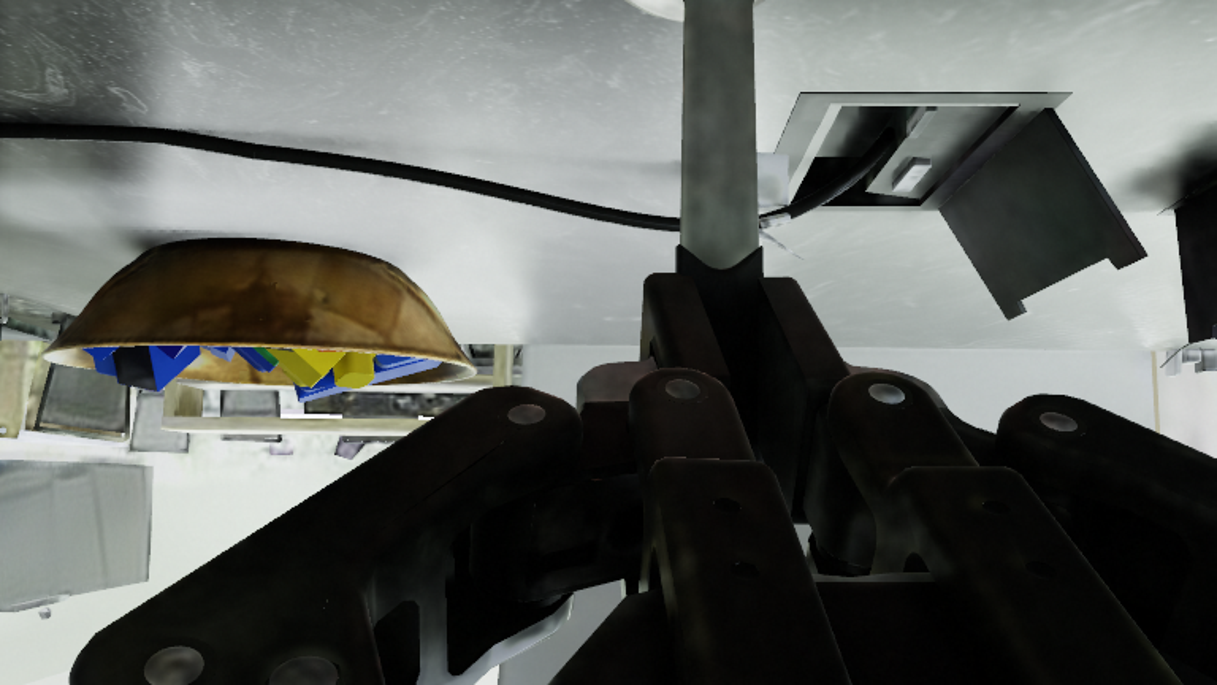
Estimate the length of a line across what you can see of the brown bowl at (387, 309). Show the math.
True span ≈ 26.5 cm
Opposite edges: (92, 298), (443, 318)
Apparent span = sqrt((443 - 92)^2 + (318 - 298)^2) = 352 px
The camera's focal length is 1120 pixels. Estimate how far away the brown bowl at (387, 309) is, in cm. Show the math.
Distance from the camera = focal length * true span / apparent span = 1120 * 26.5 / 352 = 84.3 cm
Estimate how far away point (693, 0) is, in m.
0.171
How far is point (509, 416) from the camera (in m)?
0.121
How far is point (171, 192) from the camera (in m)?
0.728
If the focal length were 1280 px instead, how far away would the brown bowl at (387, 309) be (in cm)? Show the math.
Distance from the camera = focal length * true span / apparent span = 1280 * 26.5 / 352 = 96.4 cm
